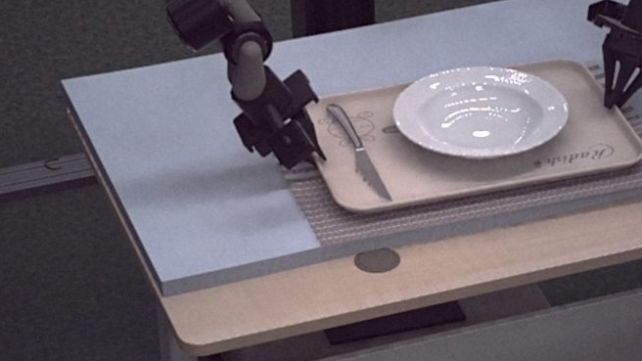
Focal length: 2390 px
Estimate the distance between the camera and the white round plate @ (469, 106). Somewhere near 2.92 meters.
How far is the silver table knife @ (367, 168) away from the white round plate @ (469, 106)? That's roughly 0.18 meters.
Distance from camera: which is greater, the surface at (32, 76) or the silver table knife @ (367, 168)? I'd go with the surface at (32, 76).
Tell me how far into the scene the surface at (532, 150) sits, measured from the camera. 2.84 meters or so.
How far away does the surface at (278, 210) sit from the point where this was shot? 2.77 meters or so.
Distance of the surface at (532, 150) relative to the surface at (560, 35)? About 0.31 meters, straight-line.
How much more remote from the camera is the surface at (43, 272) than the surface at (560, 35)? 0.76 meters more distance.
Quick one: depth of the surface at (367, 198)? It's about 2.77 meters away.
